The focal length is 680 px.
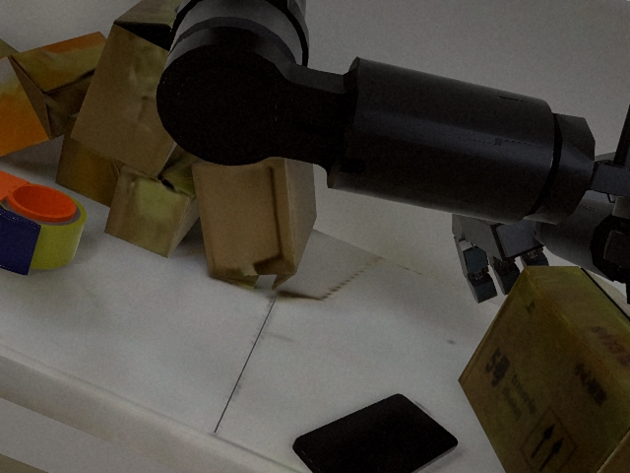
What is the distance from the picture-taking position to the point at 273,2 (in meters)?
0.375

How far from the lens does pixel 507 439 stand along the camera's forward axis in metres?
0.691

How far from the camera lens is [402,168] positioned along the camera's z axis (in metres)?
0.345

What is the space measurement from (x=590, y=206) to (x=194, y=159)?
0.511 m

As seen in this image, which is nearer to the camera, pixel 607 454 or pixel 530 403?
pixel 607 454

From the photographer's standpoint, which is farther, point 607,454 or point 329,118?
point 607,454

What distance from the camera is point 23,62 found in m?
0.779

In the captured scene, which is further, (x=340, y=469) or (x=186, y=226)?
(x=186, y=226)

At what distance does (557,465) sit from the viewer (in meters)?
0.619

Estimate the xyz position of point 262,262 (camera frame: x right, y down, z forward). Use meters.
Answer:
(-0.061, 0.030, 0.783)

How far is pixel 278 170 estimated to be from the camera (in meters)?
0.740

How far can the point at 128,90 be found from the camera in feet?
2.313

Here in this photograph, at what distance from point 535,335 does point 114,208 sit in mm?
485

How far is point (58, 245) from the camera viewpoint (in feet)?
2.260

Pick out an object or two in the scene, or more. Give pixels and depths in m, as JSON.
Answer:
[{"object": "black phone", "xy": [348, 440], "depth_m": 0.629}]

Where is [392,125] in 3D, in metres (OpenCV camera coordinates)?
(0.038, -0.055, 0.337)

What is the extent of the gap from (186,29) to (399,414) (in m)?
0.468

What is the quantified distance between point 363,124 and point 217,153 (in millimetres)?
87
